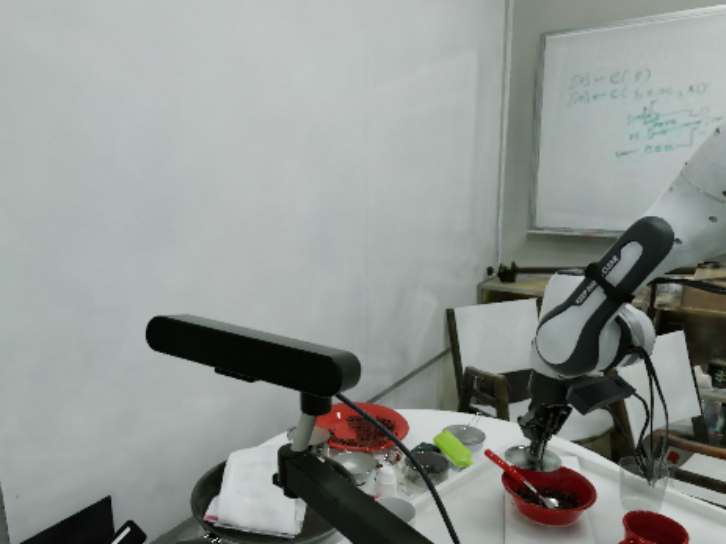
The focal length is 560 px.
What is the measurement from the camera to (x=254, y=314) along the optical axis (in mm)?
1417

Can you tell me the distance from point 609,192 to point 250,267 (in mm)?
1916

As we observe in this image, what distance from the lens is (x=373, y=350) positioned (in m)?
1.961

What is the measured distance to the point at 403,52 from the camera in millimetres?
1928

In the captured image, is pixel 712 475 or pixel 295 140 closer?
pixel 295 140

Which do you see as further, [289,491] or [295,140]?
[295,140]

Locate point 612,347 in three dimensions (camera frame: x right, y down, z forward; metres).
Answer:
(0.349, 0.107, 0.827)

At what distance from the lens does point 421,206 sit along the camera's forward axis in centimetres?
215.5

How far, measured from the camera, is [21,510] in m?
0.939

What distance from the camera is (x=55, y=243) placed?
951 millimetres

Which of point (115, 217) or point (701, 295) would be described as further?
point (701, 295)

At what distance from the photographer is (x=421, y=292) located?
87.86 inches

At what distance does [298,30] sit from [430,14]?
78.6 centimetres

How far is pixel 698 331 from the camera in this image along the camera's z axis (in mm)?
2531

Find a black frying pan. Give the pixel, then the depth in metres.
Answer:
(314,540), 0.921 metres

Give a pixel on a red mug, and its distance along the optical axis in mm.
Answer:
(656, 533), 966 mm

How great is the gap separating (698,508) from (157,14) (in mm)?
1392

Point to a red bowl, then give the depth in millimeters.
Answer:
(588, 493), 1067 millimeters

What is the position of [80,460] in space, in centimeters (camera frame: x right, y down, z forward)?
(-54.3, 36.2, 103.1)

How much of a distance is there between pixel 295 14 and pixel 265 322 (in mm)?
792
